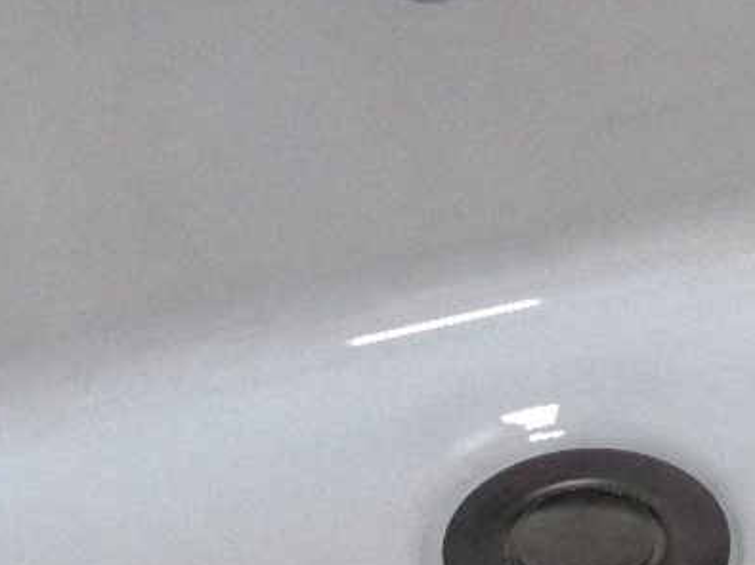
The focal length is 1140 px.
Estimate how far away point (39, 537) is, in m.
0.262
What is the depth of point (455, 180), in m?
0.288
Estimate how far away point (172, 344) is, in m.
0.292
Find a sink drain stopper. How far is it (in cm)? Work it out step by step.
Location: (549, 537)
Edges: (512, 541), (655, 541)
Apparent span = 655 - 512 = 143 px
True span ~ 3.1 cm
Distance = focal length * true span / apparent span = 1140 * 3.1 / 143 = 24.7 cm
